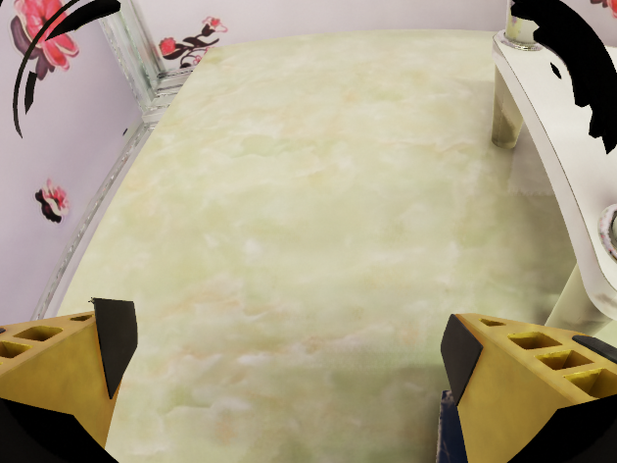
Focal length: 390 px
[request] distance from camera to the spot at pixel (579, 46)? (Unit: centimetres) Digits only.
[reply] 1.2
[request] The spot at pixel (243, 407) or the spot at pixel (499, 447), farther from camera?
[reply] spot at pixel (243, 407)
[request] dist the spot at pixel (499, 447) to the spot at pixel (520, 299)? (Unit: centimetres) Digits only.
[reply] 13.1
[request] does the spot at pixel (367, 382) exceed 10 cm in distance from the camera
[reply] Yes
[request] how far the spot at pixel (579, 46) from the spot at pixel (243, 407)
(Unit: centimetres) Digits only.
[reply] 18.3
